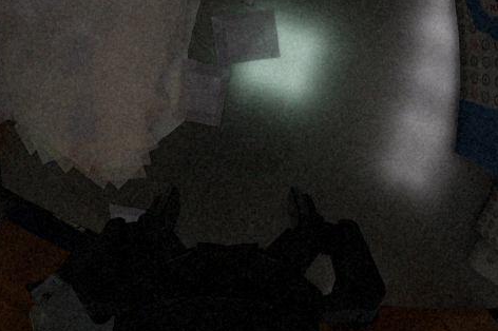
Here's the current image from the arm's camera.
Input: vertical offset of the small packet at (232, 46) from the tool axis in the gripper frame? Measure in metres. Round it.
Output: Up 0.11 m.
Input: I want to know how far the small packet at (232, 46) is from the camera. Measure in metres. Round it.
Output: ~0.26 m.
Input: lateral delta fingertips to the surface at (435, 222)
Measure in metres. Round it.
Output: Right 0.30 m.
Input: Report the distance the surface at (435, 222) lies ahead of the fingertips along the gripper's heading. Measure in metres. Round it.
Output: ~0.11 m.
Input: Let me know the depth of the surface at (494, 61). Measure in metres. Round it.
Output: ~0.19 m.
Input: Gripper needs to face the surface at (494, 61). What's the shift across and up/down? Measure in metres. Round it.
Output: Right 0.28 m; up 0.13 m.
